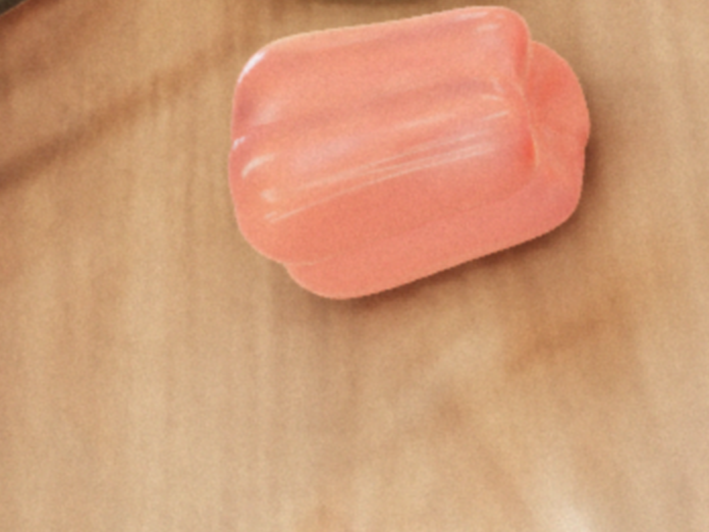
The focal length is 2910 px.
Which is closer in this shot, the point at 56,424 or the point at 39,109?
the point at 56,424

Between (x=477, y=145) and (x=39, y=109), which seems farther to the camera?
(x=39, y=109)

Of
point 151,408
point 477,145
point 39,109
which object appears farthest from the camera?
point 39,109

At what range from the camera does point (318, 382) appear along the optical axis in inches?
21.64

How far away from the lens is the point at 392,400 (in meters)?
0.537

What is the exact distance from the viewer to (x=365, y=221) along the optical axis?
520mm

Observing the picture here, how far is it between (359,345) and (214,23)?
0.097 m

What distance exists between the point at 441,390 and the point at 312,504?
0.105 feet

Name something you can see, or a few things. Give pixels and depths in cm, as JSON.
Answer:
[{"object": "red toy bell pepper", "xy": [388, 104], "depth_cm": 51.5}]

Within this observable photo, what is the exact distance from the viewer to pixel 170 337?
0.578m

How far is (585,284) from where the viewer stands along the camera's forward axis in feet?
1.718

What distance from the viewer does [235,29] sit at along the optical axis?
23.94 inches

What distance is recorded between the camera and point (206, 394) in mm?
565

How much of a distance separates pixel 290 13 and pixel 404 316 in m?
0.086

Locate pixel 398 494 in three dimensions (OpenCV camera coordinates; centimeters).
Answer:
(0.8, 4.1, 52.6)

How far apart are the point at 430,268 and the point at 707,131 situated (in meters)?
0.056

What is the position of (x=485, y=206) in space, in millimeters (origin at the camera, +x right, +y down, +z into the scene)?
(23, -11, 519)

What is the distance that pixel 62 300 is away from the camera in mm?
601
